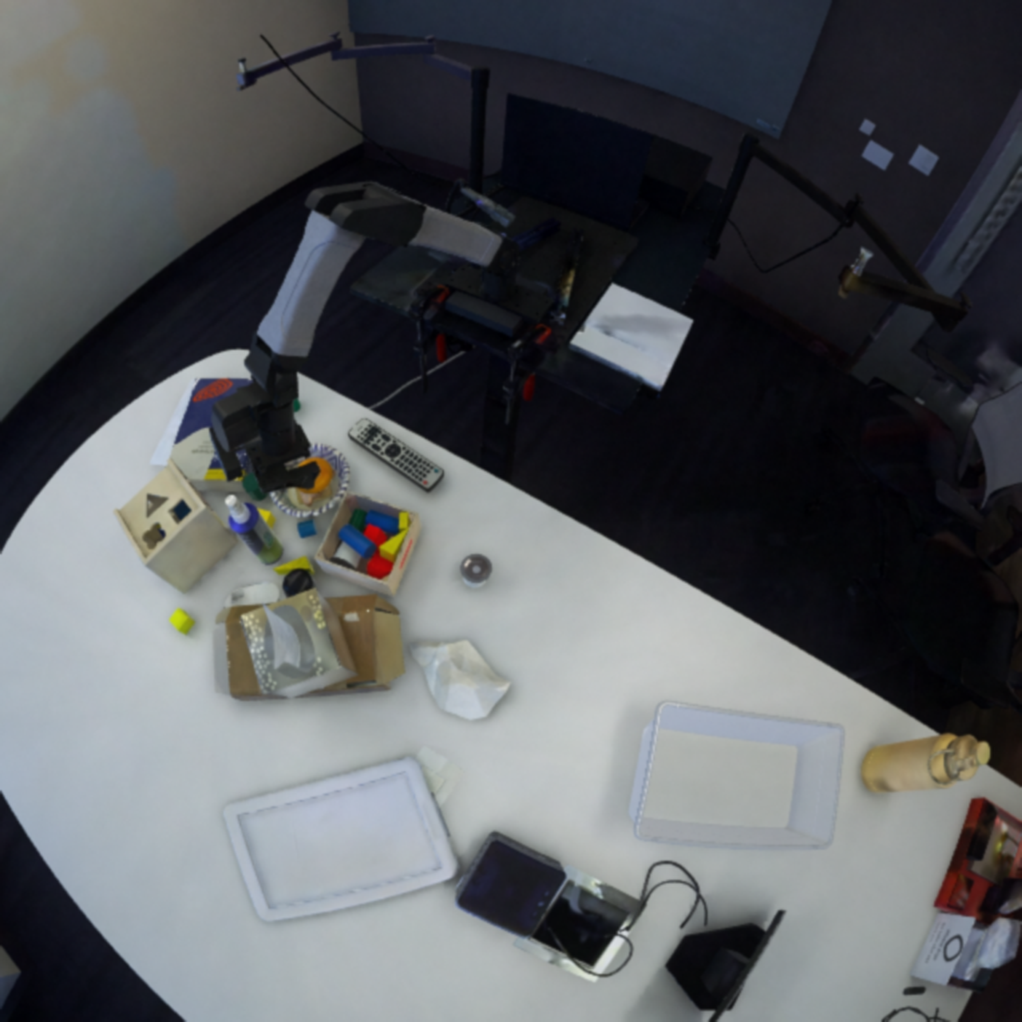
Operator: How long is the crumpled paper at <460, 682>, as best you can tell?
A: 0.036m
B: 0.314m
C: 0.074m
D: 0.153m
Robot: D
Operator: need width of the crumpled paper at <460, 682>
A: 0.044m
B: 0.097m
Robot: B
Operator: closer one? the clear plastic container / the black screen at <594, 184>
A: the clear plastic container
B: the black screen
Robot: A
